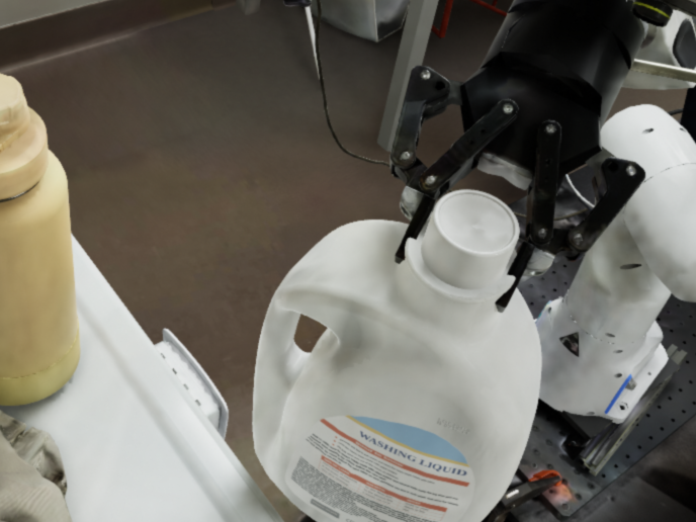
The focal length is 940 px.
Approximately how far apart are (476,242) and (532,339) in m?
0.104

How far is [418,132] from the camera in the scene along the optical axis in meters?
0.519

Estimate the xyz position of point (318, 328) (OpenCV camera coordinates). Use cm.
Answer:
(-7.1, 16.1, 225.7)

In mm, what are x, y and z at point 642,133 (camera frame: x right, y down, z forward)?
(324, -141, 1020)

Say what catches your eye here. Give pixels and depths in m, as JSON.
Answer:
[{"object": "white detergent bottle", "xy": [389, 448], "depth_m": 0.560}]

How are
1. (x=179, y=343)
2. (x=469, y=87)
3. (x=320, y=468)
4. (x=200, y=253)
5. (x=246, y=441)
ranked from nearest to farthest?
(x=469, y=87) → (x=320, y=468) → (x=179, y=343) → (x=246, y=441) → (x=200, y=253)

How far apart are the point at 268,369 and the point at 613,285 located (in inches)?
22.37

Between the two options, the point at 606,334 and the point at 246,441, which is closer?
the point at 606,334

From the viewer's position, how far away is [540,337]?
1.229m

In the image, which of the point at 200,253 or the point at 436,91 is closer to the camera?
the point at 436,91

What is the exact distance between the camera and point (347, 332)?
536mm

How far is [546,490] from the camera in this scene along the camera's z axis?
3.852 feet

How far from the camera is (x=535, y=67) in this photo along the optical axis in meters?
0.502

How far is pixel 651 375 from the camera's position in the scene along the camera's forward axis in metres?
1.275

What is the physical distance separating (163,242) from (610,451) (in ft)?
4.689

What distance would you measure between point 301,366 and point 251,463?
1.412 meters

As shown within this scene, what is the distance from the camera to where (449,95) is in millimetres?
520

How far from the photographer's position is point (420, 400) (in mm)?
520
